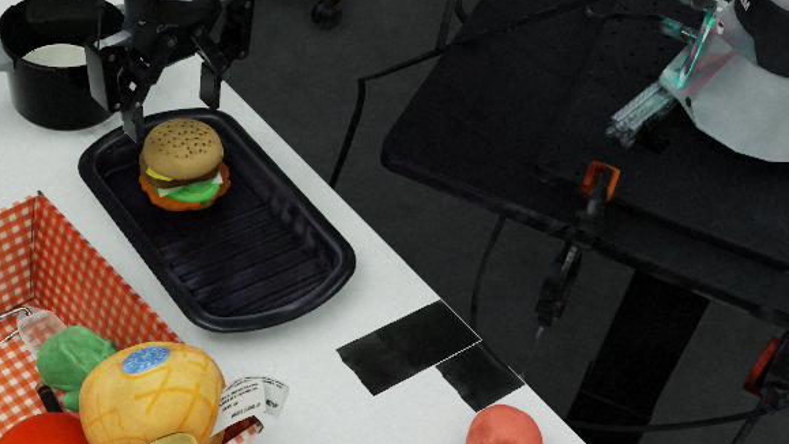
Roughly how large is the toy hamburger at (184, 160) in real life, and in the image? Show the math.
Actual size ≈ 7.8 cm
Opposite edges: (184, 118), (184, 210)
Apparent size = 210 − 118 = 92 px
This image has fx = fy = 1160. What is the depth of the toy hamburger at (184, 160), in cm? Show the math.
Distance from the camera = focal length × actual size / apparent size = 1160 × 7.8 / 92 = 98.3 cm
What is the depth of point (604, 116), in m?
1.113
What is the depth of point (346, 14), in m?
2.538
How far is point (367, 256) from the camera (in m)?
0.975
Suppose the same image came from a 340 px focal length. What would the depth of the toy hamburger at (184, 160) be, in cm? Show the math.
Distance from the camera = focal length × actual size / apparent size = 340 × 7.8 / 92 = 28.8 cm
